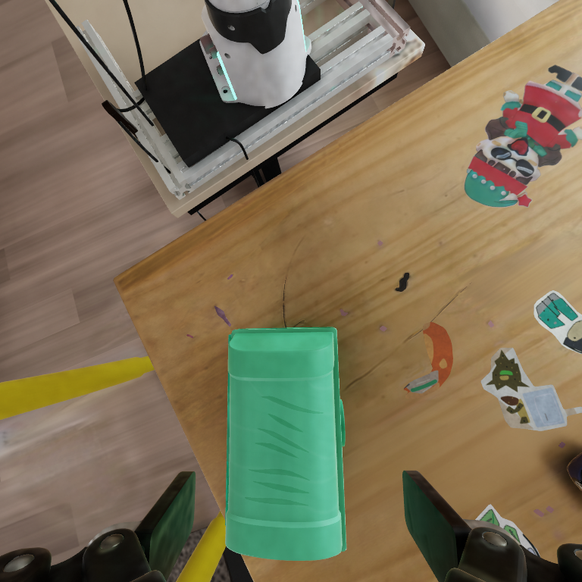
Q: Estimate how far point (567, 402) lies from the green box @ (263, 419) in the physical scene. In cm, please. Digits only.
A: 25.7
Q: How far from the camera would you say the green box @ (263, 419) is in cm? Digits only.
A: 16.2
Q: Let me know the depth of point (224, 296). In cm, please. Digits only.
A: 27.9
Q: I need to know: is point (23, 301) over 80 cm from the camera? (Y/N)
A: Y.
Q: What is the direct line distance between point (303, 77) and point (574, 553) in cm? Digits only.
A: 60.6
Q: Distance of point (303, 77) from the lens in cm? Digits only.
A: 48.3
